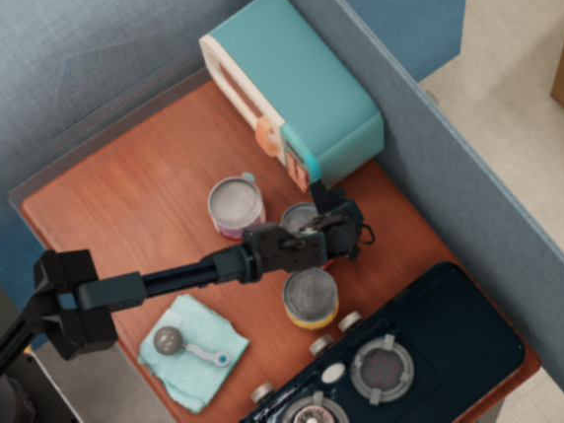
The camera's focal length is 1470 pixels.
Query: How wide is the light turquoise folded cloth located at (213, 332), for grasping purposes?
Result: ~0.11 meters.
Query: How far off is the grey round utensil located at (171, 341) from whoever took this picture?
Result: ~1.73 meters.
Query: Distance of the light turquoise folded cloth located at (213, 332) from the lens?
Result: ~1.75 meters.
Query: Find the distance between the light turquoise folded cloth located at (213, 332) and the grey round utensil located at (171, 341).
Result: ~0.05 meters.
